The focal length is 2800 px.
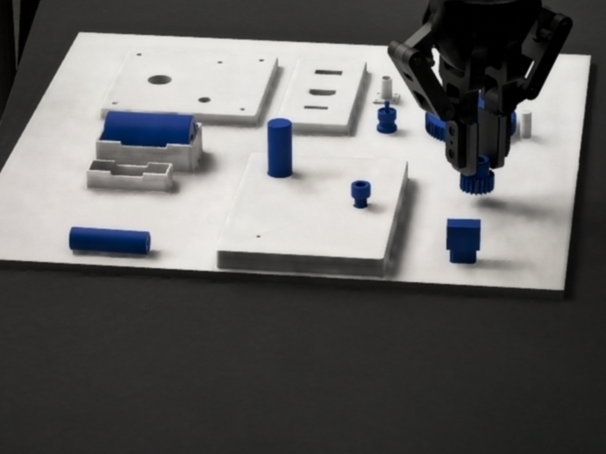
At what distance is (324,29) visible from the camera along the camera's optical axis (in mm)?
2123

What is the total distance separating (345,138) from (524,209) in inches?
6.43

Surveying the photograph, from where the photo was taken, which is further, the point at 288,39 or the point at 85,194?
the point at 288,39

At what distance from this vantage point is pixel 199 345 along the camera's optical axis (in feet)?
5.467

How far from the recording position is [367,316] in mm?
1698

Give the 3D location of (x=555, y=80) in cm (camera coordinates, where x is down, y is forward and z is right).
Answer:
(-10.6, 201.4, 18.2)

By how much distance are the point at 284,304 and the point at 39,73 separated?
1.356ft

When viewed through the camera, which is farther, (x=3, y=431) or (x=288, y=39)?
(x=288, y=39)

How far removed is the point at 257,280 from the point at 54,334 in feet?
0.452

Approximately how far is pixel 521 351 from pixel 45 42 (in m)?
0.591

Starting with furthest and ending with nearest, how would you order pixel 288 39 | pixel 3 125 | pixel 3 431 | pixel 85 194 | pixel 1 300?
1. pixel 288 39
2. pixel 3 125
3. pixel 85 194
4. pixel 1 300
5. pixel 3 431

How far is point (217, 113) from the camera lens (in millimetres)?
1943

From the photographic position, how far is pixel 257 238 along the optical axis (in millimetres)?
1751

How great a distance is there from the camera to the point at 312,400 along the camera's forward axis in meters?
1.606

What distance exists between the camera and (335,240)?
174.8 cm

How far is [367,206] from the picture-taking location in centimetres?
179.3

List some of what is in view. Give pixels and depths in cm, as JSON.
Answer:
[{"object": "blue thick cylinder", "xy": [154, 134], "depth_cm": 186.9}, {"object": "blue peg", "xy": [278, 149], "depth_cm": 182.5}, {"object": "blue stepped cylinder", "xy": [387, 125], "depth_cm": 192.8}, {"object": "blue thin cylinder", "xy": [115, 241], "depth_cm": 175.7}, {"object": "blue rectangular block", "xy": [462, 241], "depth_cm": 173.9}]

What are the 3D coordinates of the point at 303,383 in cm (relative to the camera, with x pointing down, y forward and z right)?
(9.1, 162.3, 0.0)
